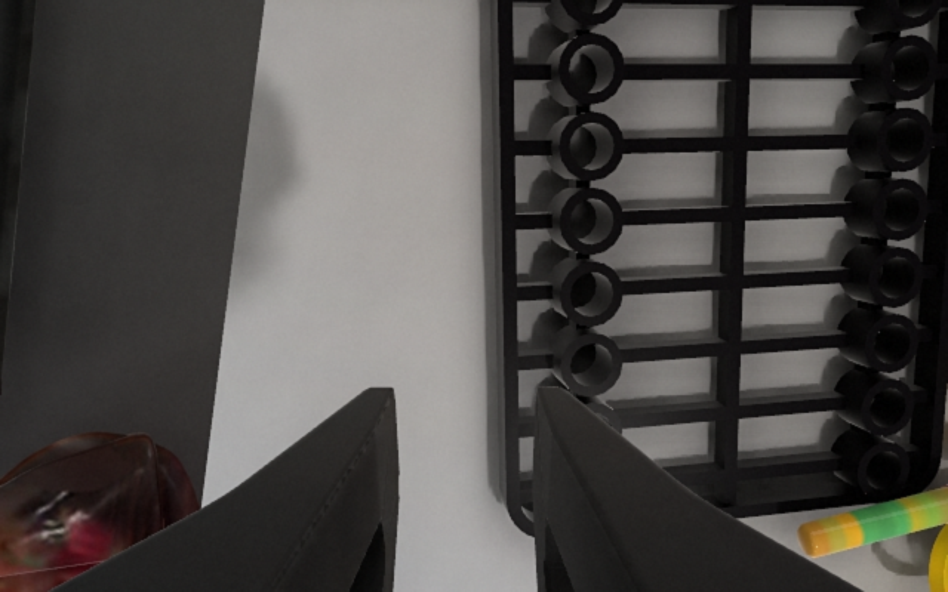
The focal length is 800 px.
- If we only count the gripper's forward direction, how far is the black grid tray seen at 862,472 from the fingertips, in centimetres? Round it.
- about 7 centimetres
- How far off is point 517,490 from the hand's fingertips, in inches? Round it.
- about 3 inches
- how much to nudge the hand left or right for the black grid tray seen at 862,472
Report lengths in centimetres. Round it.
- right by 9 centimetres
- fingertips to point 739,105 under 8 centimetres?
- nope
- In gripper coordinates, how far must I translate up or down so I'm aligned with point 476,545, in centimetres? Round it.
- down by 8 centimetres
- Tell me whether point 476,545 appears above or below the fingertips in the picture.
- below
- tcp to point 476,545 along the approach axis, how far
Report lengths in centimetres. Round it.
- about 6 centimetres
